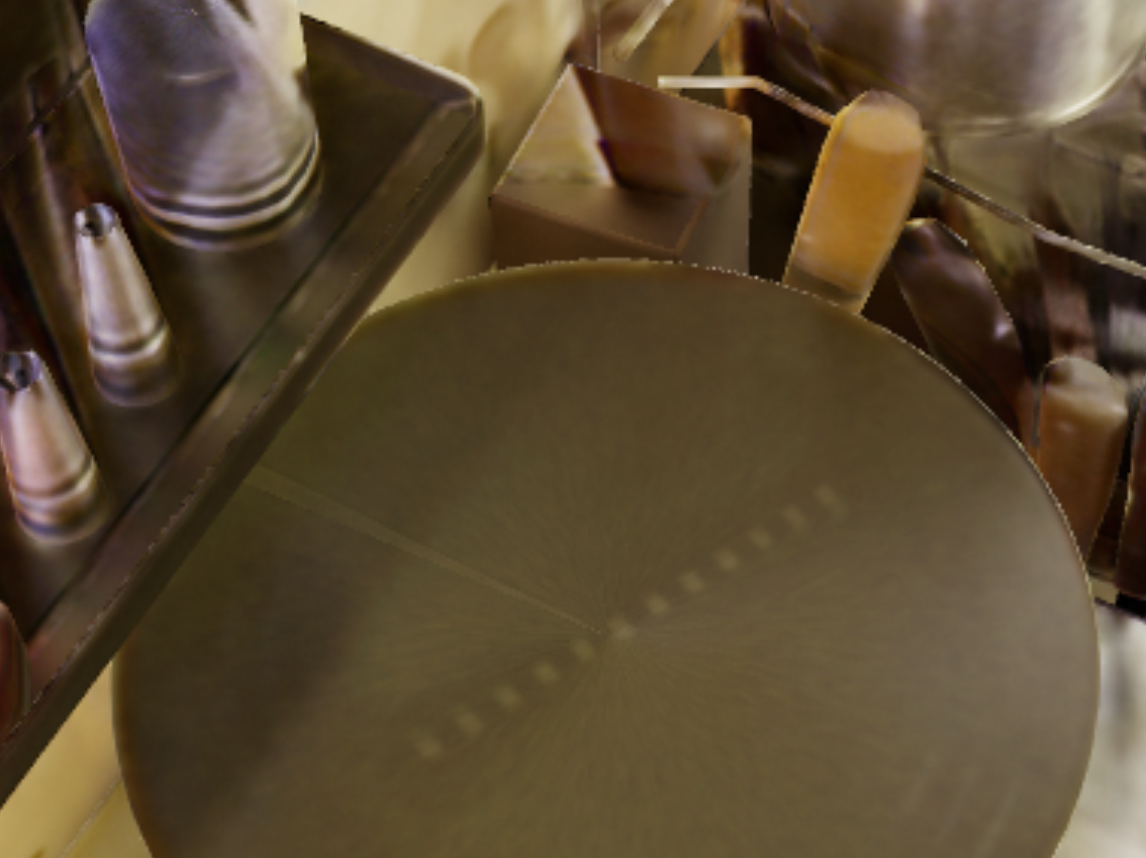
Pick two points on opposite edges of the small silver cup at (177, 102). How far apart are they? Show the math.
True span ~ 4.8 cm
Edges: (106, 115), (309, 81)
Apparent span = sqrt((309 - 106)**2 + (115 - 81)**2) = 206 px
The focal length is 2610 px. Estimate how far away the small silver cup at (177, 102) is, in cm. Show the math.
Distance = focal length * true span / apparent span = 2610 * 4.8 / 206 = 60.8 cm
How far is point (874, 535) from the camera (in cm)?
81.5
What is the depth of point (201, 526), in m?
0.601
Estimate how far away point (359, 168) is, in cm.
66.0
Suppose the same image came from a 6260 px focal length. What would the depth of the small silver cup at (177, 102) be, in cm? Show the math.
Distance = focal length * true span / apparent span = 6260 * 4.8 / 206 = 145.9 cm
